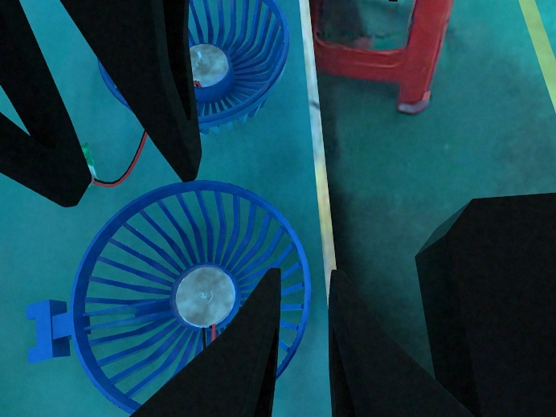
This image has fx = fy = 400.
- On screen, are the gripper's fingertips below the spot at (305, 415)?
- No.
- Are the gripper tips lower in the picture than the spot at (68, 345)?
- No.
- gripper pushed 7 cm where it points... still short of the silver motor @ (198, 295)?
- No.
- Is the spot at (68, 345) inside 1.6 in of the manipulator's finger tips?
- No.
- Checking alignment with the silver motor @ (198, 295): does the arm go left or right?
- Left, no doubt.
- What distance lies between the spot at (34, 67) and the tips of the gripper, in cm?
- That's about 9.1 cm.
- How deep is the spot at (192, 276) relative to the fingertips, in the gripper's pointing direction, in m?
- That'd be 0.042 m.
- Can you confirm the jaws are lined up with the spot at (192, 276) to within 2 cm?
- No.
